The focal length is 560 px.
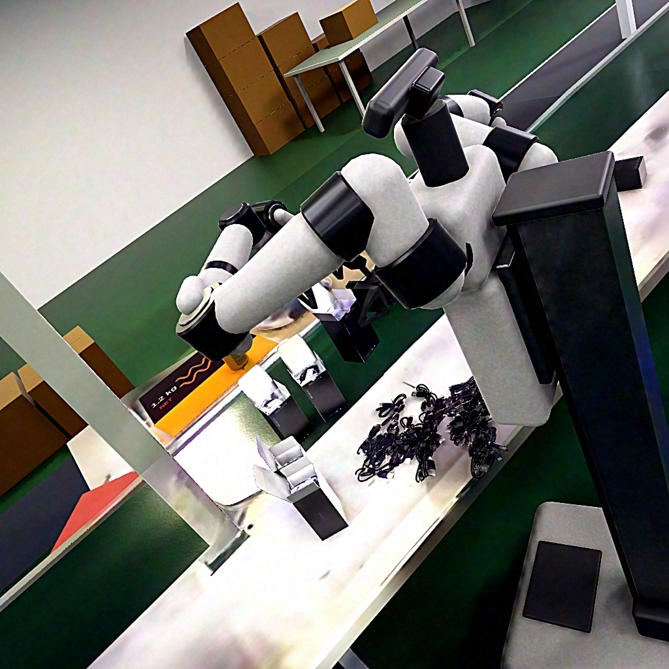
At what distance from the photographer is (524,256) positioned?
72.8 centimetres

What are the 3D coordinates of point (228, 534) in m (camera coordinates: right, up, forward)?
(-0.211, -0.399, 1.124)

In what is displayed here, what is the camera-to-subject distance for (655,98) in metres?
1.80

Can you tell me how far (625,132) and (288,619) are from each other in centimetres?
165.0

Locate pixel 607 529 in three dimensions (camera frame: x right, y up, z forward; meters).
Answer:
(0.673, -0.481, 1.393)

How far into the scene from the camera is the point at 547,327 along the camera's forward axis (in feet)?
2.59

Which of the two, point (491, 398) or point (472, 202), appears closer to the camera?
point (472, 202)

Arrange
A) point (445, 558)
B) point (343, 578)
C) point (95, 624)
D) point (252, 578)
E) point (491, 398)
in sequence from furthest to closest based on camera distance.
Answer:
1. point (445, 558)
2. point (95, 624)
3. point (252, 578)
4. point (343, 578)
5. point (491, 398)

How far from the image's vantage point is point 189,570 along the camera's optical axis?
1.13 metres

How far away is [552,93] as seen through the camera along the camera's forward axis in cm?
223.3

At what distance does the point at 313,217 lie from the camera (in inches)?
24.37

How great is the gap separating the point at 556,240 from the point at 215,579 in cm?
86.1

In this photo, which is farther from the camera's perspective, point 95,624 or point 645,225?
point 645,225

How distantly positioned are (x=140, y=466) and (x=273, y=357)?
664 millimetres

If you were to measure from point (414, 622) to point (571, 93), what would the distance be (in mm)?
1927

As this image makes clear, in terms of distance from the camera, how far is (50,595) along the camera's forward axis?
4.182 feet

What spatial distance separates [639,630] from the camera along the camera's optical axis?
117.5 centimetres
